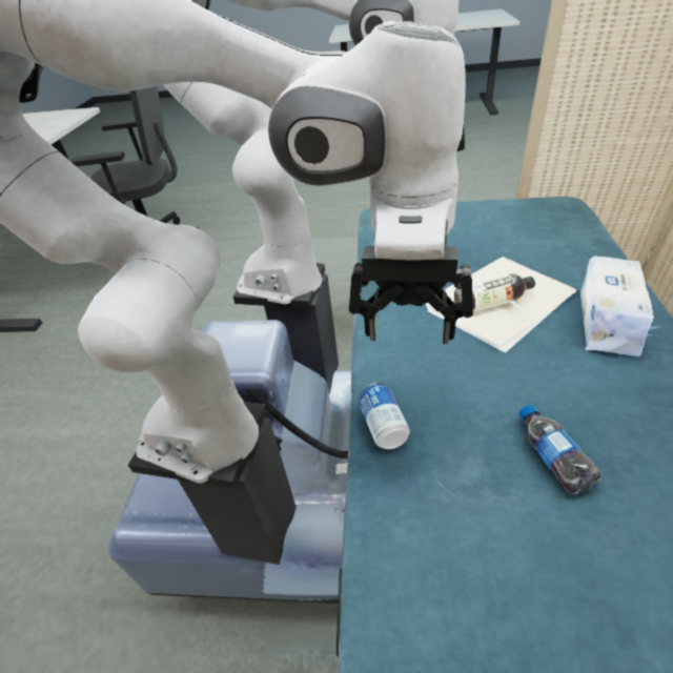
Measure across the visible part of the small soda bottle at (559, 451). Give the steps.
True size ≈ 5.5 cm
Edge pixels: (545, 463), (573, 440)
Size in the image = sqrt((573 - 545)^2 + (463 - 440)^2) = 36 px
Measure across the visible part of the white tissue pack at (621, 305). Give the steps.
True size ≈ 14.5 cm
Edge pixels: (582, 309), (650, 303)
Size in the image = sqrt((650 - 582)^2 + (309 - 303)^2) = 68 px
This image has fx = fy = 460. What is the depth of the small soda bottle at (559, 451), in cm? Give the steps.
Depth = focal length * true size / size in the image = 460 * 5.5 / 36 = 70.3 cm
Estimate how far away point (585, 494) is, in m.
0.720
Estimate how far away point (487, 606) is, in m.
0.617
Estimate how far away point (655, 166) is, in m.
1.424
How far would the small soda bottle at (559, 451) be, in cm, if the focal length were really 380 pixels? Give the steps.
Depth = focal length * true size / size in the image = 380 * 5.5 / 36 = 58.1 cm
